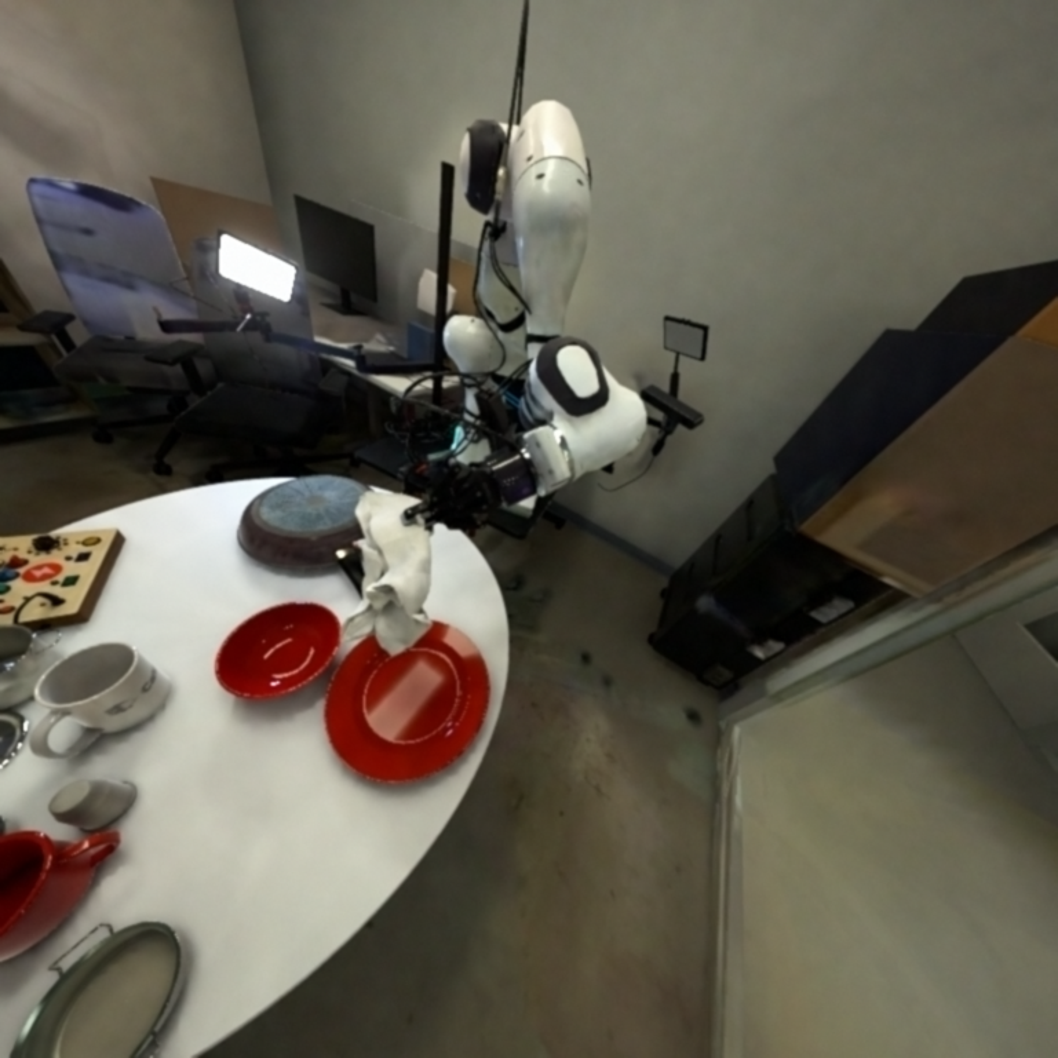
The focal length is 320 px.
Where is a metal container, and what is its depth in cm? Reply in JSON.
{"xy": [90, 999], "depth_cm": 30.0}
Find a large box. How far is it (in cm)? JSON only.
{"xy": [878, 453], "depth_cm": 79.7}
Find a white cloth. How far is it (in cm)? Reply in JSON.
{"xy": [404, 598], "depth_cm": 34.9}
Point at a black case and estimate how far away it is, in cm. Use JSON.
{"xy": [745, 615], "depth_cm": 123.0}
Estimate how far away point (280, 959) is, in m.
0.34
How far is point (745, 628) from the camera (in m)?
1.26
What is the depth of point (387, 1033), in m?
0.71
